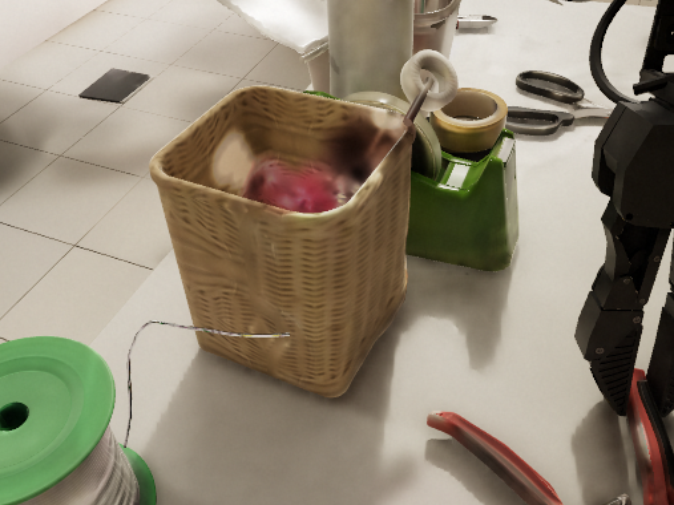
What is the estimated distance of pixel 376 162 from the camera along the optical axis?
0.427 m

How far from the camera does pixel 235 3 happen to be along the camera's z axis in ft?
1.817

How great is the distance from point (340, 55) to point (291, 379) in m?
0.264

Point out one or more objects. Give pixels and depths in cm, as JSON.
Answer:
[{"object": "black handled scissors", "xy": [569, 100], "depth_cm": 67.8}, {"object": "wicker basket", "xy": [251, 209], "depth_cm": 33.3}, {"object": "white packet", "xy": [281, 16], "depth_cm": 55.5}]

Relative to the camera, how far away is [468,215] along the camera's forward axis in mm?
489

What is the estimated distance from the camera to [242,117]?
1.429 ft

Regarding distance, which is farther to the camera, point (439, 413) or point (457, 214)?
point (457, 214)

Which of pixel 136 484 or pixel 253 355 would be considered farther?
pixel 253 355

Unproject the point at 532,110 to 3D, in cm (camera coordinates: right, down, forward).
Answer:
(20.0, -14.5, 66.3)

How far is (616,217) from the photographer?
0.353 meters

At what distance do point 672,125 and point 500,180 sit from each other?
0.154 meters

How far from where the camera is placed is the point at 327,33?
1.805 feet

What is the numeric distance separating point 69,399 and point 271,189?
0.223m

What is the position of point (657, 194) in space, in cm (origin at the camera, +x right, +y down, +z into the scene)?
(16.1, -2.9, 32.7)

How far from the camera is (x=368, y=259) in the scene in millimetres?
378

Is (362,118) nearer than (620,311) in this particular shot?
No

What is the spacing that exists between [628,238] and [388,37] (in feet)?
0.800

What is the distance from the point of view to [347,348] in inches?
15.60
